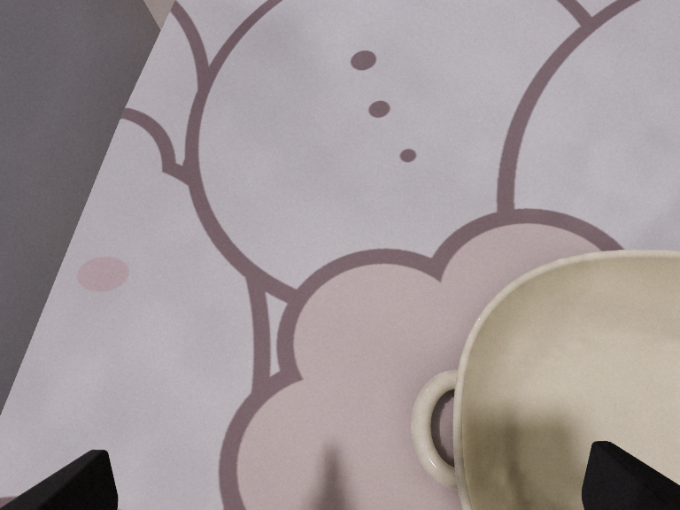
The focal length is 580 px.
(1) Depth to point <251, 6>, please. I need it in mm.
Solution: 455 mm
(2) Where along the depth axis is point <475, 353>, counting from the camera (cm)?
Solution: 26.6 cm
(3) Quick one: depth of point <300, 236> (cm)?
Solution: 35.6 cm
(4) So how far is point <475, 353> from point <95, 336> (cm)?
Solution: 22.6 cm
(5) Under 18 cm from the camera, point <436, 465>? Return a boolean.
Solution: False
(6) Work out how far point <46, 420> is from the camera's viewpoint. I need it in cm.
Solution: 33.2 cm
